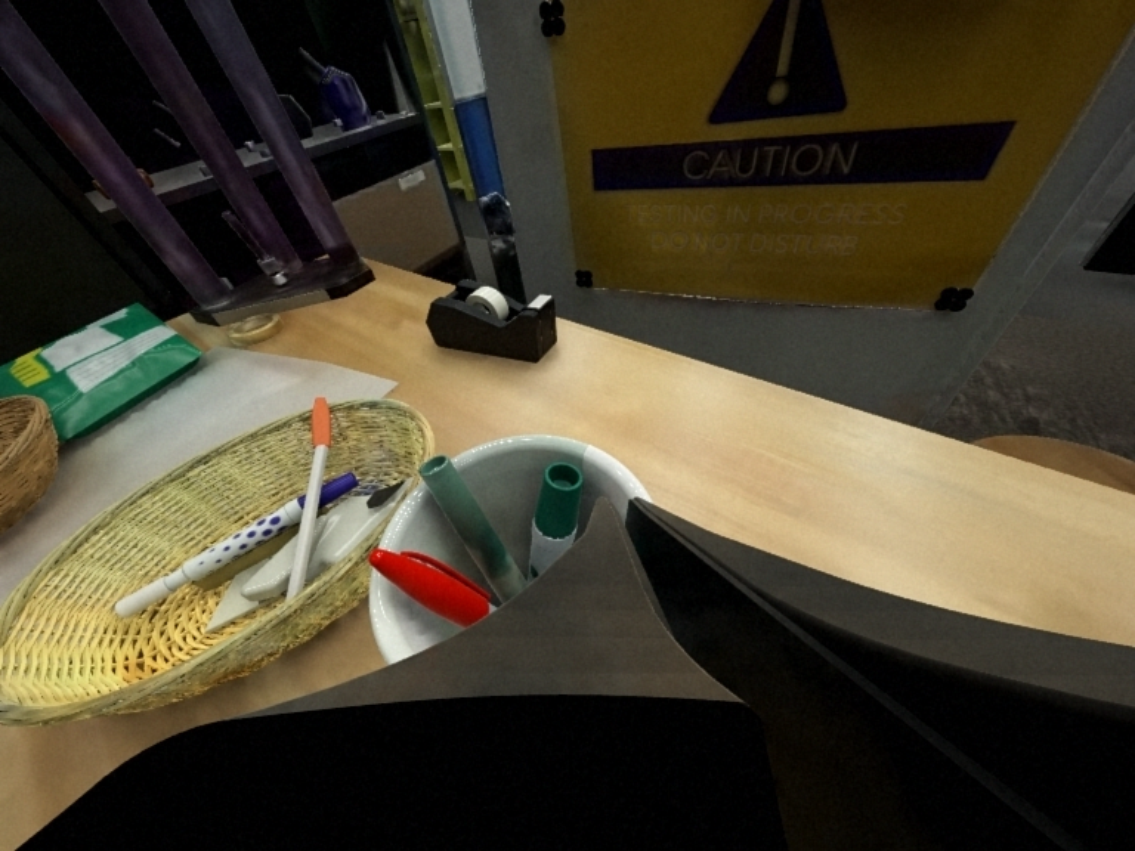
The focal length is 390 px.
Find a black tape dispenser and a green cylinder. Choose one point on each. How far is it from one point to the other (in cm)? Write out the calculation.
Black tape dispenser: pixel (531, 337), depth ≈ 39.4 cm
Green cylinder: pixel (457, 498), depth ≈ 13.8 cm
Offset across the image ≈ 11.3 cm
Depth offset = 39.4 - 13.8 = 25.6 cm
Straight-line distance = √(offset across the image² + depth offset²) = √(11.3² + 25.6²) = 28.0 cm
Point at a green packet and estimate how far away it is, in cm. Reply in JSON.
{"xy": [101, 381], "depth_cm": 41.8}
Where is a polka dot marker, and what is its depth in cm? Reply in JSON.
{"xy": [231, 548], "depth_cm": 25.5}
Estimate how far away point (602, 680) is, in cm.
1.7
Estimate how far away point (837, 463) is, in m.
0.288
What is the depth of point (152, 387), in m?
0.451
